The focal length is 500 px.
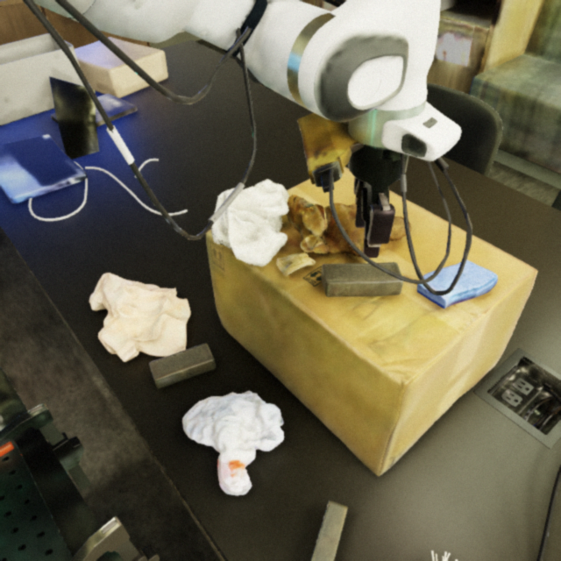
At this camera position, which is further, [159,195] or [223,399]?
[159,195]

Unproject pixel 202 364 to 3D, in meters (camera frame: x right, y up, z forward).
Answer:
(-0.154, -0.166, 0.991)

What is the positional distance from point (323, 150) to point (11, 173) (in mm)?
1307

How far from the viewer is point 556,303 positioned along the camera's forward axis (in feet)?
3.702

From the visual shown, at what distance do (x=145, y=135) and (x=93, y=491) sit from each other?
119.3 centimetres

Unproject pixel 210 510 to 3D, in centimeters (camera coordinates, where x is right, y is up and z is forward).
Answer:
(-11.3, -37.5, 81.4)

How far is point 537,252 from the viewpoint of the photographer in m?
1.255

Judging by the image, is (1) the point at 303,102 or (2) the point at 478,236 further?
(2) the point at 478,236

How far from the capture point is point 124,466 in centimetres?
163.7

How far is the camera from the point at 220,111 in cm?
187.3

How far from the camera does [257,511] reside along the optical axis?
2.662 feet

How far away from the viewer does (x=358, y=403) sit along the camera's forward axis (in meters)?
0.783

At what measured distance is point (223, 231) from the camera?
2.739 ft

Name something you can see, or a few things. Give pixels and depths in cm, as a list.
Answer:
- white towel (250,242): 82.0 cm
- crumpled cream cloth (149,324): 104.8 cm
- white cloth (245,433): 85.1 cm

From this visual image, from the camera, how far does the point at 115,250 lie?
51.14 inches

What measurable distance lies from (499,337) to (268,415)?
435mm

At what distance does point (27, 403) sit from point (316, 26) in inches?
70.31

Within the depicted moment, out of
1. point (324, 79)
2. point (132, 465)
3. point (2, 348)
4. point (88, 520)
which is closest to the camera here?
point (324, 79)
